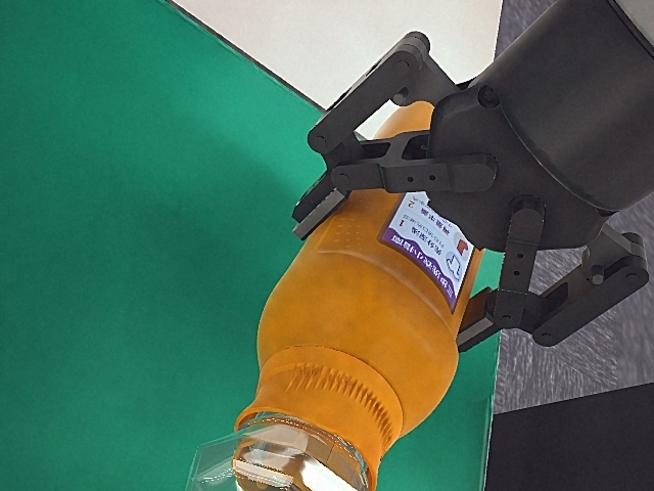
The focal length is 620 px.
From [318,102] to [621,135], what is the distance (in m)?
0.355

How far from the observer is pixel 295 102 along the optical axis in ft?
1.655

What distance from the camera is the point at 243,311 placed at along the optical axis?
0.408m

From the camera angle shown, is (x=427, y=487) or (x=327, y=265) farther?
(x=427, y=487)

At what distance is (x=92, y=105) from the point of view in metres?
0.400

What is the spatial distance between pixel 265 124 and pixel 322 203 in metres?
0.218

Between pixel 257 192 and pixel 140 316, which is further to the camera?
pixel 257 192

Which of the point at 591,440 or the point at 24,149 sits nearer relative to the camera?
the point at 24,149

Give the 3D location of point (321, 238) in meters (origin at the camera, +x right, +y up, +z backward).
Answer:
(-0.002, 0.003, -0.263)

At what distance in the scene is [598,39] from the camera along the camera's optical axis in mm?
189

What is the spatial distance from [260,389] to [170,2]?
35.8 cm

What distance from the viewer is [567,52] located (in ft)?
0.646

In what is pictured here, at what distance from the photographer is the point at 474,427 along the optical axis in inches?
19.11

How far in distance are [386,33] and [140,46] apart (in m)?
0.269

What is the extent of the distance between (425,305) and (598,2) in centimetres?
11.6

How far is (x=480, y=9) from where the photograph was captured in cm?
73.8

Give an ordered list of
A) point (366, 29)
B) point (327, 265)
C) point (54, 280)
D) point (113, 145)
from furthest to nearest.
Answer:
point (366, 29) > point (113, 145) > point (54, 280) > point (327, 265)

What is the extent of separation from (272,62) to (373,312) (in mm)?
343

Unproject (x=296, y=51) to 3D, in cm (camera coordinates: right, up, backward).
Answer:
(-2.6, 16.5, -53.2)

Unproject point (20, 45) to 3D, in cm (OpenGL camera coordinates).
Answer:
(-19.1, 12.4, -38.8)

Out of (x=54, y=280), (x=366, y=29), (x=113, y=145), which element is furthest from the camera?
(x=366, y=29)

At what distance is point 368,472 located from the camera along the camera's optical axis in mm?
215

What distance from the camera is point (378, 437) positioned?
20.8 centimetres
